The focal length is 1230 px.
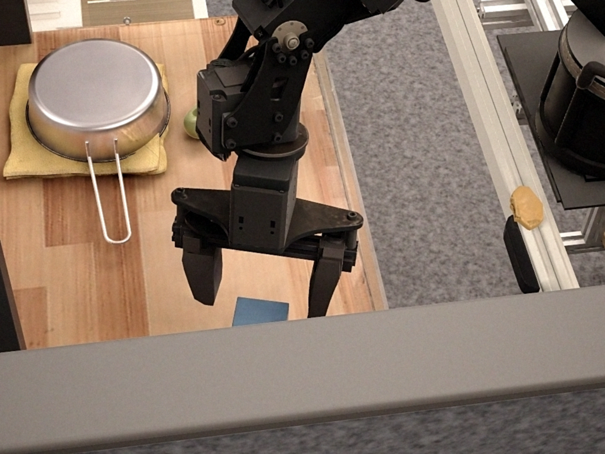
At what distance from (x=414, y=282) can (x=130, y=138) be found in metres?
0.76

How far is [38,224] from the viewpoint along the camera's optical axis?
805 millimetres

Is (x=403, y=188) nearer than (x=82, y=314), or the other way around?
(x=82, y=314)

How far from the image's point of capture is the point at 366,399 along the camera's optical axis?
0.46 metres

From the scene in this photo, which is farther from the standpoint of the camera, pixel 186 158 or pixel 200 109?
pixel 186 158

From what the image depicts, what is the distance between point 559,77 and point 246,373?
428mm

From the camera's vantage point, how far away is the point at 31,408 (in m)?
0.46

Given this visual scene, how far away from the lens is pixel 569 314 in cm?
49.1

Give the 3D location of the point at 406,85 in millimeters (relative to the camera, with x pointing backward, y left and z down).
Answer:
(-1738, -147, -200)

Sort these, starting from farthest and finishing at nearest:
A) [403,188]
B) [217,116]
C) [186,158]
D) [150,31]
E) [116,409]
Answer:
1. [403,188]
2. [150,31]
3. [186,158]
4. [217,116]
5. [116,409]

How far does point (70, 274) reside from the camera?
30.75 inches

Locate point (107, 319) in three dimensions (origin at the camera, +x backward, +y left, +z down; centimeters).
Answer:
(-76.1, 12.1, 5.7)

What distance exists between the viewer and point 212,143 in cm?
59.6

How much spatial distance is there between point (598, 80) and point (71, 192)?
13.82 inches

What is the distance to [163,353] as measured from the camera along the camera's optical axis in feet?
1.55

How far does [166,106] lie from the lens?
2.816ft

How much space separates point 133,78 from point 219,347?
0.40 metres
